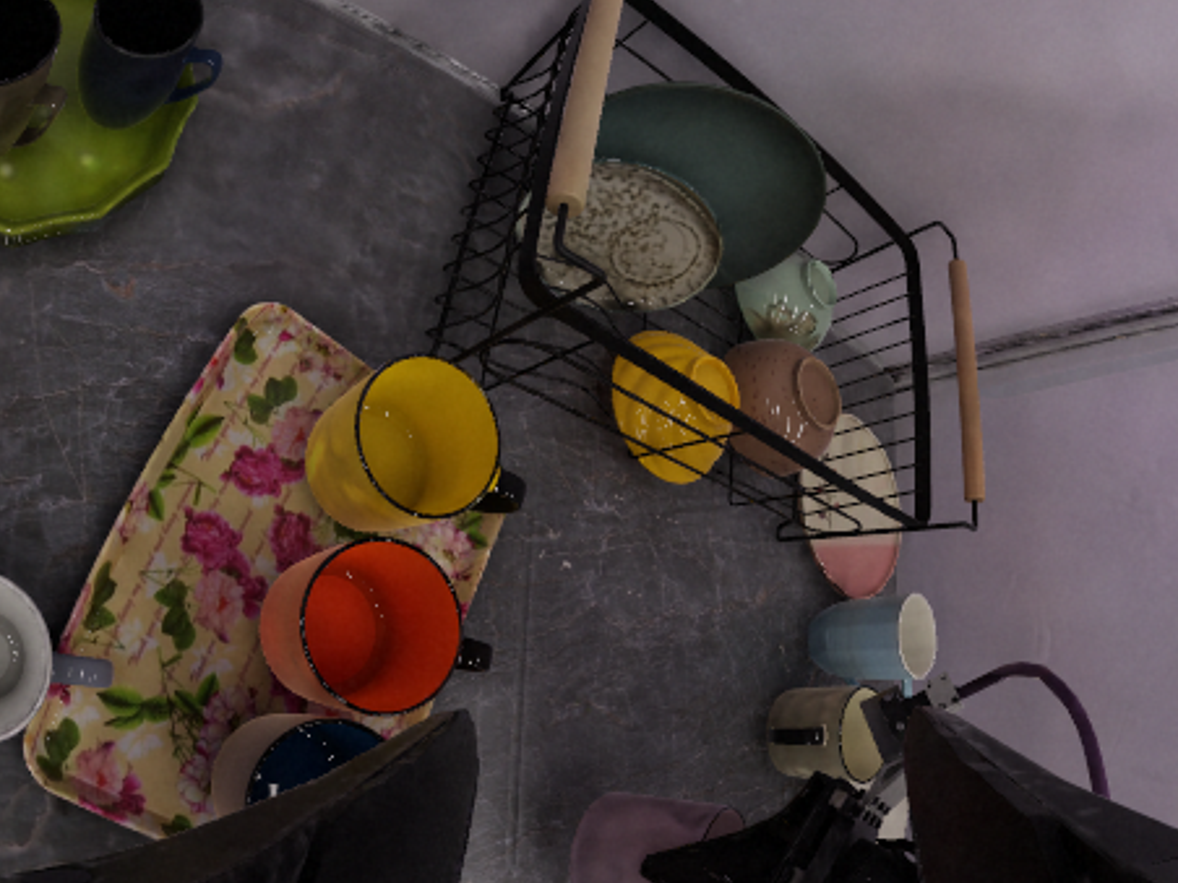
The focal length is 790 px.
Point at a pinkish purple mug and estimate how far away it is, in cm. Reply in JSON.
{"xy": [658, 824], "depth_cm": 44.4}
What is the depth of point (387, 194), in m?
0.476
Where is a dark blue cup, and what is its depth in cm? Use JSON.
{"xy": [121, 79], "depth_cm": 27.8}
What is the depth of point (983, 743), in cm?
9.6
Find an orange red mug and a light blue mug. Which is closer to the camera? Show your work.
Orange red mug: at (373, 660), depth ≈ 43.3 cm
Light blue mug: at (866, 623), depth ≈ 72.3 cm
Compare the depths: 43.3 < 72.3
Closer: orange red mug
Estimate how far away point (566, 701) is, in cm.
55.2
